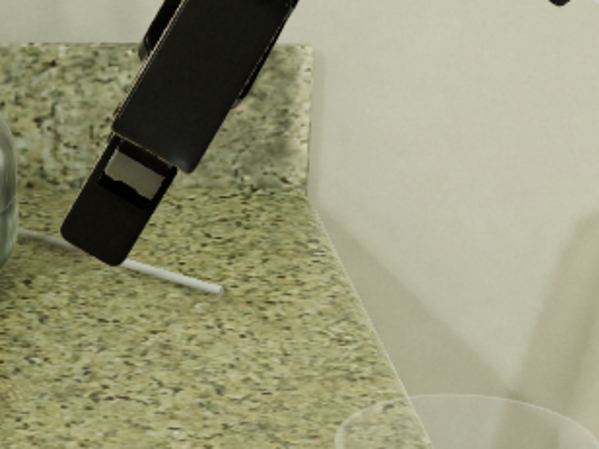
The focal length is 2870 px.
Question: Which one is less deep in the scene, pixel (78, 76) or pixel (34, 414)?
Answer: pixel (34, 414)

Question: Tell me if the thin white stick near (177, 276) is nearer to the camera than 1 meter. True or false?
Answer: False

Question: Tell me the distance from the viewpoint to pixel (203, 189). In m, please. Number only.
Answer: 2.08

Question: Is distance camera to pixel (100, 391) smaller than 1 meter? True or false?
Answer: False

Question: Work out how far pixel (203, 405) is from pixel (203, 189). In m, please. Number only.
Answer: 0.40

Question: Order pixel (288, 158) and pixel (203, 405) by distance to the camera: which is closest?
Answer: pixel (203, 405)

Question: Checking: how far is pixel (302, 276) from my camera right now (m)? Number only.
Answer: 1.92

